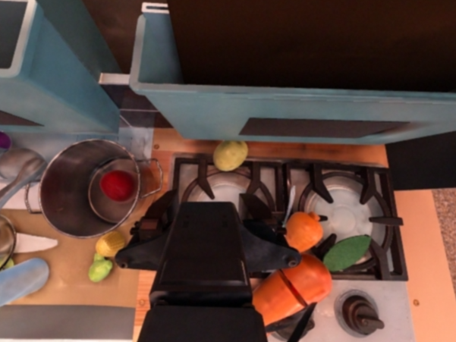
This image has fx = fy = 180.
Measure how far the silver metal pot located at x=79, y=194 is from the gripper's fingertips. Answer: That's about 16.7 centimeters.
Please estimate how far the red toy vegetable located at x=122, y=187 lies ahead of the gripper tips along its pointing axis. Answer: The red toy vegetable located at x=122, y=187: 3.5 centimeters.
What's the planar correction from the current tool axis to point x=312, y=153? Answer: Go 14.2 centimeters right and 1.3 centimeters up.
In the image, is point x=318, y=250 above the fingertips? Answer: No.
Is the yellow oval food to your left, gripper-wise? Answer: no
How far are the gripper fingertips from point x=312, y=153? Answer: 17.6 centimeters from the fingertips.
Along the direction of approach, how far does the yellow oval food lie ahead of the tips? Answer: Approx. 4.4 centimeters.
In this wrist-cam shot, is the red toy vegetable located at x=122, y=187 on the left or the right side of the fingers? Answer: I'm going with left.
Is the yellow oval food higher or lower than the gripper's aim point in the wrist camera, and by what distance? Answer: Approximately 2.6 centimeters up.
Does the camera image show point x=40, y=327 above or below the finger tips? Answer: In the camera image, point x=40, y=327 is below the finger tips.
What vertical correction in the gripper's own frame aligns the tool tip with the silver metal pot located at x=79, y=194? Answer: Move 2.3 centimeters down.
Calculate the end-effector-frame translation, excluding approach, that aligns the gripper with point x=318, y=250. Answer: 12.0 centimeters right and 7.6 centimeters down, roughly.
